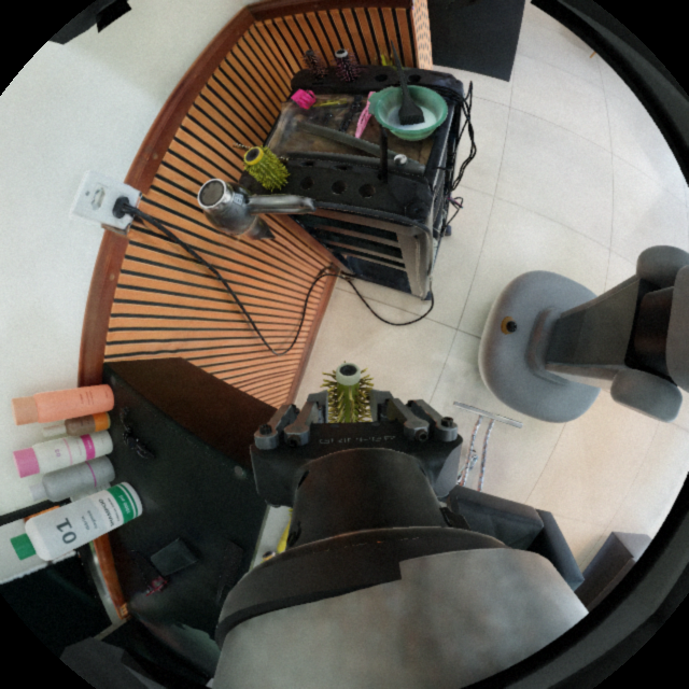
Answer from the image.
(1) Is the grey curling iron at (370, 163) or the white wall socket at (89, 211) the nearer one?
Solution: the white wall socket
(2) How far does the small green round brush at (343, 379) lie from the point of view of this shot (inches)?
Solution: 7.9 inches
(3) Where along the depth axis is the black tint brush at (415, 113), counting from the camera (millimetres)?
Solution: 403 millimetres
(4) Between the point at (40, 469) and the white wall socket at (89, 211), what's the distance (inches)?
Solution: 16.2 inches
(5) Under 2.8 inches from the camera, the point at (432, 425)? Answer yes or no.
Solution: no
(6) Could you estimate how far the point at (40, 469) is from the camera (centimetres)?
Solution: 25.0 centimetres
